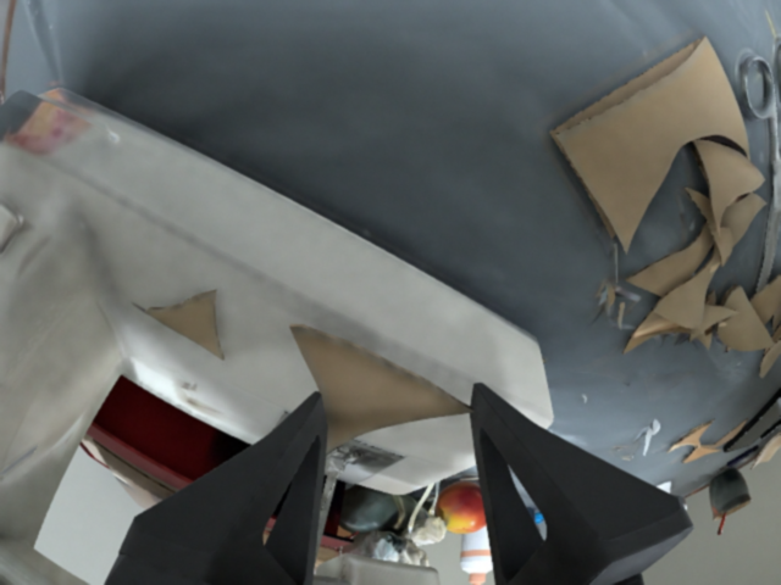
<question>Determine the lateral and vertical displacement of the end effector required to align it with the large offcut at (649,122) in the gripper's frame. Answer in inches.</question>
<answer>4.4 right / 4.0 up</answer>
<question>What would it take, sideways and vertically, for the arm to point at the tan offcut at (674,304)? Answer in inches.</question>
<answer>7.0 right / 0.1 up</answer>
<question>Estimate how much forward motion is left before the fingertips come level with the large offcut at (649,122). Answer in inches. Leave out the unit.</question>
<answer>1.8</answer>
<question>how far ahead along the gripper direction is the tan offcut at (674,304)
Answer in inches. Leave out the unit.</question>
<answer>2.5</answer>
